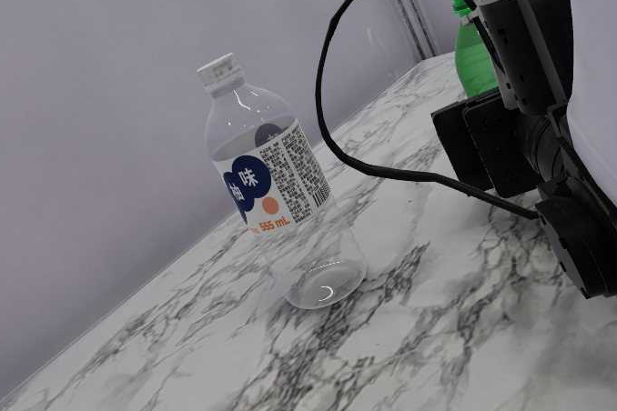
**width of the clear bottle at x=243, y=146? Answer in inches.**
Approx. 2.7 inches.

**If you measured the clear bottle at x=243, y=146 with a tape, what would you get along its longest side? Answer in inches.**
Approx. 7.1 inches.

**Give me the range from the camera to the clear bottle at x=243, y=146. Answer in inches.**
Approx. 15.2 inches.

